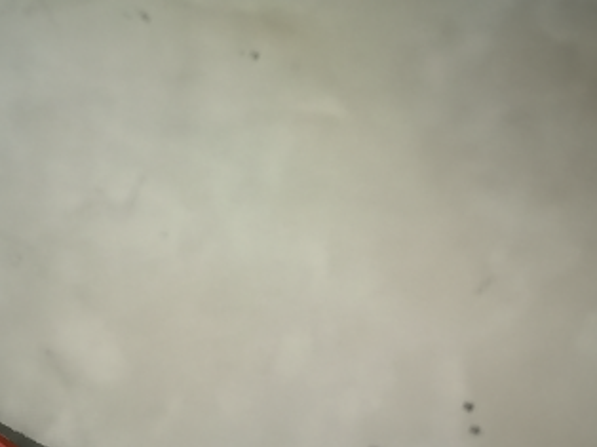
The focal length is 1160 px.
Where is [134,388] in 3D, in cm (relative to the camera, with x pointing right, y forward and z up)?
(-3.7, 26.1, -3.7)

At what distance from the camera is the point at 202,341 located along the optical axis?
262 mm

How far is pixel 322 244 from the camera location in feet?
0.867

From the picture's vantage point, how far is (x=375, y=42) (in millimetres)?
268

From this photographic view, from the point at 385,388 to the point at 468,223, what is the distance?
4.2cm

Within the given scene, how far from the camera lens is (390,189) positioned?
266 millimetres

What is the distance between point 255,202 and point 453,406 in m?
0.064

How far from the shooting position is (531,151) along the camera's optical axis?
26.8 centimetres

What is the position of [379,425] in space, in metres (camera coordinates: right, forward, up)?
(0.018, 0.262, -0.045)

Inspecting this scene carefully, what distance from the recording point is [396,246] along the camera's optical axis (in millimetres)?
265

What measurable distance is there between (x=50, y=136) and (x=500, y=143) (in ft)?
0.339

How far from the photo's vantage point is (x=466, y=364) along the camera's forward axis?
0.264 m

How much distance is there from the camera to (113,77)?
26.5 centimetres

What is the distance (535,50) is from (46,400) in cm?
13.7

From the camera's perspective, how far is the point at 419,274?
0.265 m

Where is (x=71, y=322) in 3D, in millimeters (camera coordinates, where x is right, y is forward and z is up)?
(-51, 261, -22)

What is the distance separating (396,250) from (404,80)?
0.039m

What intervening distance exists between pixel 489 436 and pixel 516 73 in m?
0.083
